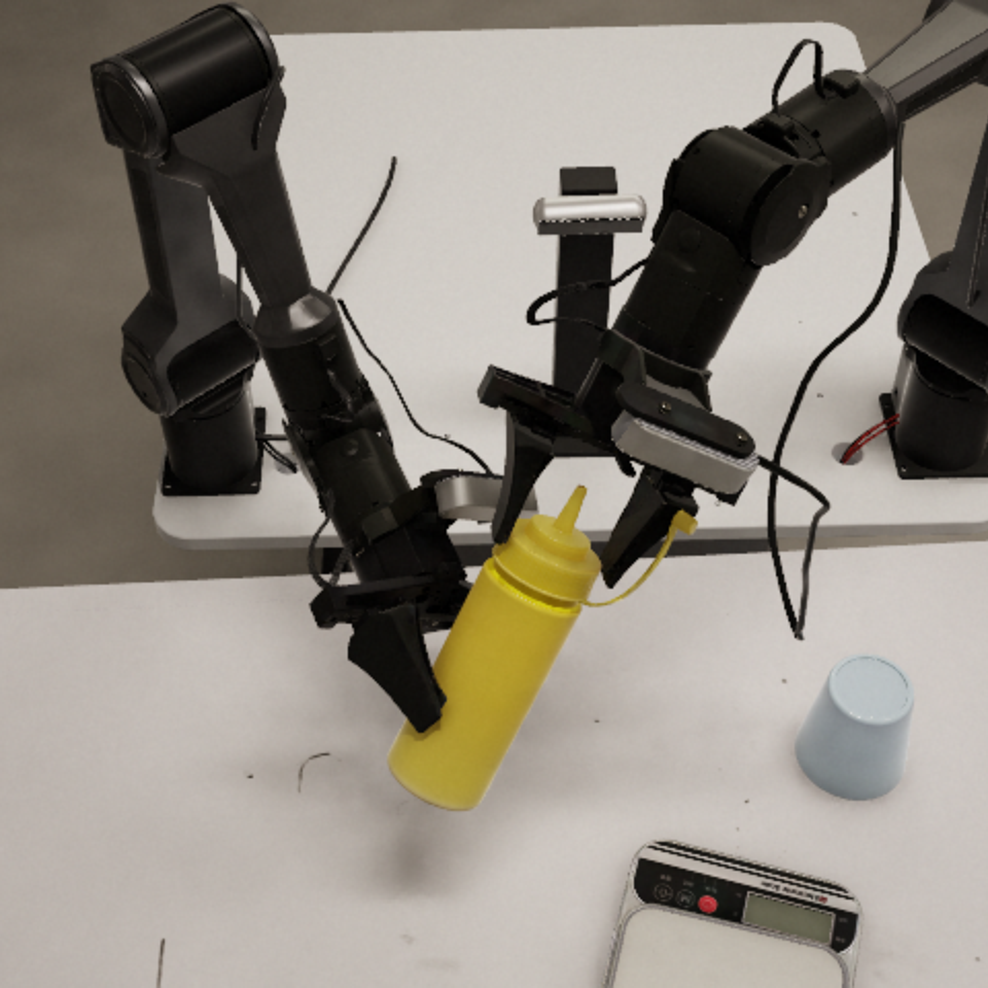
**Question:** Tell me which of the light blue cup and the yellow squeeze bottle at 509,643 is more distant from the lens.
**Answer:** the light blue cup

**Question:** Any idea how wide the light blue cup is?
**Answer:** approx. 2.7 inches

**Question:** Let me know the length of the light blue cup.
**Answer:** approx. 4.0 inches

**Question:** Measure the yellow squeeze bottle at 509,643 to the light blue cup at 834,758, straight line.
**Answer:** approx. 10.9 inches

